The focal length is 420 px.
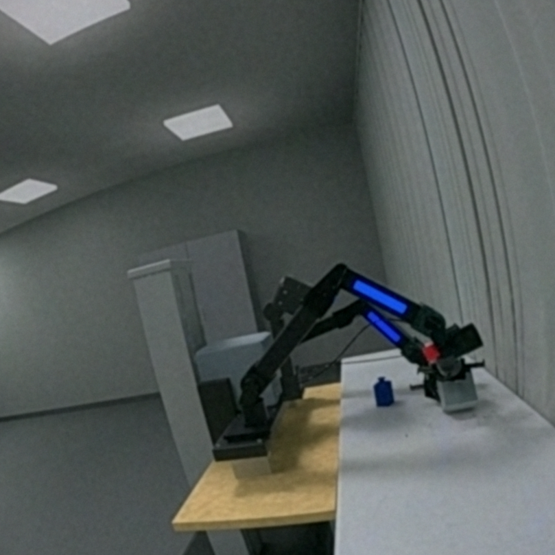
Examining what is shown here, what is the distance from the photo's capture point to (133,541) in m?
1.892

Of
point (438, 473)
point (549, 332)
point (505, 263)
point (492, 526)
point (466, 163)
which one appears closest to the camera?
point (492, 526)

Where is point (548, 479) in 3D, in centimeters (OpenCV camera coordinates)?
(49.9, 36.0, 59.4)

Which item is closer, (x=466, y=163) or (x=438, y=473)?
(x=438, y=473)

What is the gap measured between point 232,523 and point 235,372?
462 mm

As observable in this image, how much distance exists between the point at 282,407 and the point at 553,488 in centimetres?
77.1

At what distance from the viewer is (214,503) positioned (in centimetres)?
87.1

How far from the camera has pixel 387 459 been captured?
86.1cm

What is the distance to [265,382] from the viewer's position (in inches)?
37.70

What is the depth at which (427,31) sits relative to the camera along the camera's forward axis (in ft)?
4.005

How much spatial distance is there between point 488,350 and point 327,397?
616 millimetres

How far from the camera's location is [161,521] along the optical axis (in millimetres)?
2087

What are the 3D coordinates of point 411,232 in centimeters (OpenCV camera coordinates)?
(80.4, -28.3, 244.7)

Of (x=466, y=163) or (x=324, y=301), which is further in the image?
(x=466, y=163)

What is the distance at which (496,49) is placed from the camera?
790 mm

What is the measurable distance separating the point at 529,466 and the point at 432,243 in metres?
1.433

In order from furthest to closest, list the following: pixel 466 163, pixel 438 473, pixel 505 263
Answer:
pixel 466 163 → pixel 505 263 → pixel 438 473

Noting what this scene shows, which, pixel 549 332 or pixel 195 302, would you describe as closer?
pixel 549 332

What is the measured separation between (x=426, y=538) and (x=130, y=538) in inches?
79.73

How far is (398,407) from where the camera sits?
1.173 metres

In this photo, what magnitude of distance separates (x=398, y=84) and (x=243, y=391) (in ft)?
5.534

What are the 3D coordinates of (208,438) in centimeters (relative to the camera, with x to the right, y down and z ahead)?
(-21.5, 48.0, 119.4)

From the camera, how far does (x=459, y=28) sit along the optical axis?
952 mm
